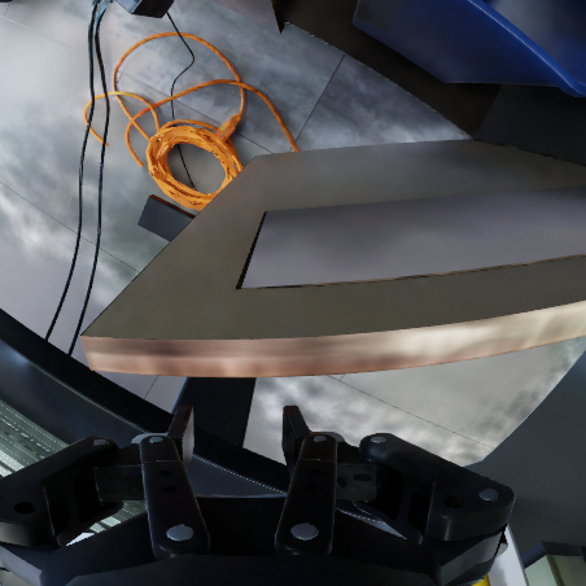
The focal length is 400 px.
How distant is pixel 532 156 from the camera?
0.501 meters

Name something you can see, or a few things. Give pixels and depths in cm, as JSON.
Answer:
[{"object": "cabinet door", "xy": [584, 239], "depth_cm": 20.1}]

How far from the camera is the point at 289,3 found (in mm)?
636

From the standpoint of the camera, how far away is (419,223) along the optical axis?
263 mm

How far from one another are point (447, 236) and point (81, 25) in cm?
101.7

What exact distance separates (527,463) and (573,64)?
1.551 m

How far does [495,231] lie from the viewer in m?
0.233

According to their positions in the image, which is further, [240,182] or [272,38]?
[272,38]

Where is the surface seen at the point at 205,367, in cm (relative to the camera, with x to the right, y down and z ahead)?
(-3.5, 3.1, 15.9)

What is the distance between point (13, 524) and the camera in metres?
0.065

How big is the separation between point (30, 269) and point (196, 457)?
3.608 feet

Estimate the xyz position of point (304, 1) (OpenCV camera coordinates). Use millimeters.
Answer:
(41, -563, 635)

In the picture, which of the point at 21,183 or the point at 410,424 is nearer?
the point at 21,183

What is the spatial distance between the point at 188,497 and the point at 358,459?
2.41 inches

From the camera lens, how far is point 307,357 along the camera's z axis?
15.5 centimetres

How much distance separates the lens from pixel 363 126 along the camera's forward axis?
0.855 m

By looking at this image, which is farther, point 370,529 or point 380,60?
point 380,60

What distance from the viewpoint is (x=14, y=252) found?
101.5cm
